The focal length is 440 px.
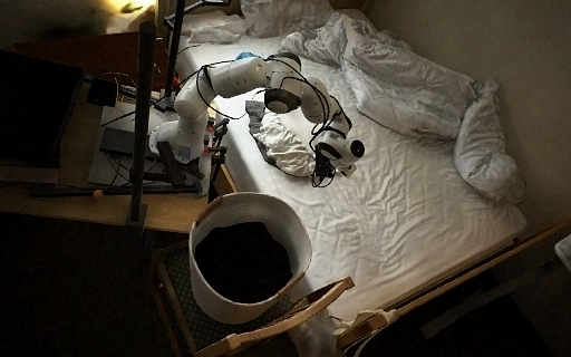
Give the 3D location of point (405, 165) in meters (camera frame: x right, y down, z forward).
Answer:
(0.656, -0.070, 2.388)

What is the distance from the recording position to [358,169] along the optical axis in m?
2.268

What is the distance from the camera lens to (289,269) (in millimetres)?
1603

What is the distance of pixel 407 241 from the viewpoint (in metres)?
2.115

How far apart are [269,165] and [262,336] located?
98.9 centimetres

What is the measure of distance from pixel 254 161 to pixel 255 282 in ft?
2.339

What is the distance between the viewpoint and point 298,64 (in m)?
1.451

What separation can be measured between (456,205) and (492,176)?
240mm

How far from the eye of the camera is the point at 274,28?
2.600 metres

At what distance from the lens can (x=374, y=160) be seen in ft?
7.682

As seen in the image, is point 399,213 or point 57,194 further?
point 399,213

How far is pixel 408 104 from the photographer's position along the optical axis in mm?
2500

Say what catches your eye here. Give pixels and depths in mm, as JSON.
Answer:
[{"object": "white basket", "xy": [244, 203], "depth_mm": 1615}, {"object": "dark gray shirt", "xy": [259, 113], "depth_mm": 2211}, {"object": "crumpled duvet", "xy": [412, 79], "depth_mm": 2535}]

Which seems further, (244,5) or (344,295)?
(244,5)

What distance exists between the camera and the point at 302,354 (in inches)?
73.91

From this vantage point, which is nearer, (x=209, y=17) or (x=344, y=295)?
(x=344, y=295)

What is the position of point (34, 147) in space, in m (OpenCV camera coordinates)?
(-0.914, -0.111, 1.586)

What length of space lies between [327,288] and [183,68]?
1.513 m
